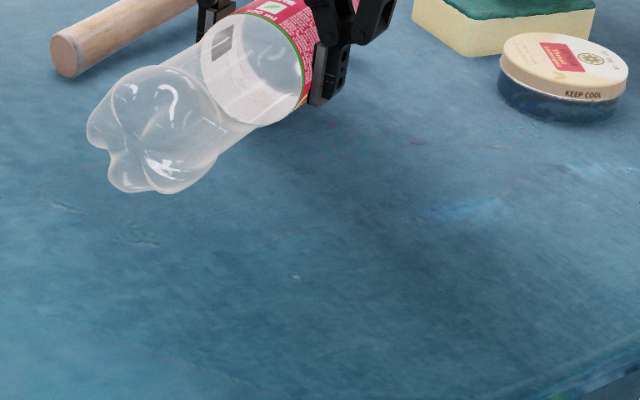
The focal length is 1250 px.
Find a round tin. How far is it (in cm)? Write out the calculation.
Pixel: (528, 102)
Edge pixels: (497, 87), (613, 114)
Span in the image = √((613 − 497)² + (114 − 87)²) = 119 px
Actual span ≈ 7.2 cm
Depth = focal length × actual span ÷ span in the image = 1250 × 7.2 ÷ 119 = 75.6 cm
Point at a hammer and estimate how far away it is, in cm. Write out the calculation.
Pixel: (92, 35)
Edge pixels: (109, 6), (130, 42)
Span in the image = √((130 − 109)² + (42 − 6)²) = 42 px
Actual span ≈ 2.4 cm
Depth = focal length × actual span ÷ span in the image = 1250 × 2.4 ÷ 42 = 71.4 cm
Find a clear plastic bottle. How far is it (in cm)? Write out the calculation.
Pixel: (172, 126)
Edge pixels: (184, 50), (237, 142)
Span in the image = √((237 − 184)² + (142 − 50)²) = 106 px
Actual span ≈ 5.3 cm
Depth = focal length × actual span ÷ span in the image = 1250 × 5.3 ÷ 106 = 62.5 cm
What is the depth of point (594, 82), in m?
0.734
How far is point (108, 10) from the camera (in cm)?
72.3
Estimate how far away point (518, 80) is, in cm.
74.6
